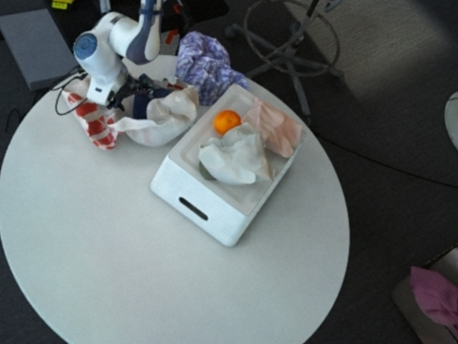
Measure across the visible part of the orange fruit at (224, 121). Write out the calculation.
Actual span ≈ 7.4 cm
Edge pixels: (215, 128), (237, 114)
Span in pixels = √((237 − 215)² + (128 − 114)²) = 26 px
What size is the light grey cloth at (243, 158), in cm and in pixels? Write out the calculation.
Actual span ≈ 15.5 cm
Edge pixels: (210, 173), (264, 149)
Span in pixels = √((264 − 210)² + (173 − 149)²) = 59 px
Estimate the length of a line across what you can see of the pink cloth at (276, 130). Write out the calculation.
Actual span ≈ 16.7 cm
Edge pixels: (248, 111), (297, 145)
Span in pixels = √((297 − 248)² + (145 − 111)²) = 60 px
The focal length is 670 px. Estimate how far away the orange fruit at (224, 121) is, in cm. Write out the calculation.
Distance = focal length × actual span ÷ span in pixels = 670 × 7.4 ÷ 26 = 190.7 cm
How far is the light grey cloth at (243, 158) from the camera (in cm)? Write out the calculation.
Distance = focal length × actual span ÷ span in pixels = 670 × 15.5 ÷ 59 = 176.0 cm
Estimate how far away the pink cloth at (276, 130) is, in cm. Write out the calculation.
Distance = focal length × actual span ÷ span in pixels = 670 × 16.7 ÷ 60 = 186.5 cm
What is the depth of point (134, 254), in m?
1.735
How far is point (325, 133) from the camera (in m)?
3.144
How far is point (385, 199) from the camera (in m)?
3.002
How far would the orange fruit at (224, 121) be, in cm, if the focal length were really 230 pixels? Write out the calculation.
Distance = focal length × actual span ÷ span in pixels = 230 × 7.4 ÷ 26 = 65.5 cm
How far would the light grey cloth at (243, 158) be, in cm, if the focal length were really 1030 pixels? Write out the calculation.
Distance = focal length × actual span ÷ span in pixels = 1030 × 15.5 ÷ 59 = 270.6 cm
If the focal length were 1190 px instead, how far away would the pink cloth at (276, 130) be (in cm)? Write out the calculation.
Distance = focal length × actual span ÷ span in pixels = 1190 × 16.7 ÷ 60 = 331.2 cm
